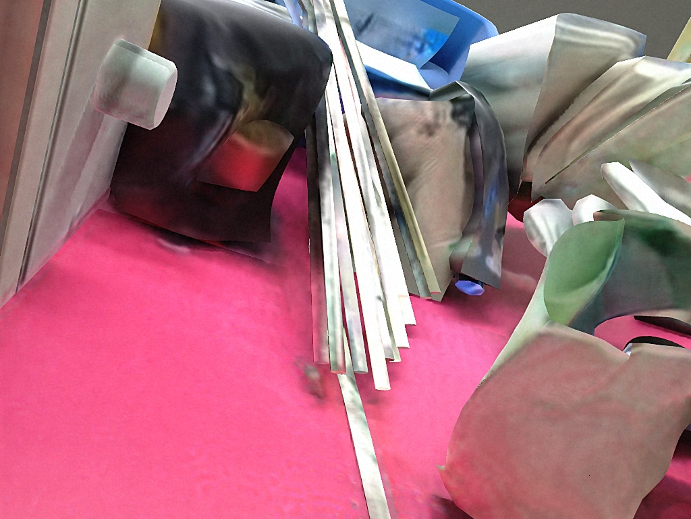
In camera coordinates, the point at (239,239) has a depth of 13.7 inches.
The distance between the camera and the point at (530,306) comes out to 9.1 inches.
Relative to the camera, the point at (619,93) sits at a depth of 14.8 inches.
The range from the camera to the point at (459,159) is 15.0 inches.
The extra depth of the point at (640,177) over the point at (546,353) is 5.8 inches.
From where the picture was taken, the point at (497,224) is about 15.2 inches away.
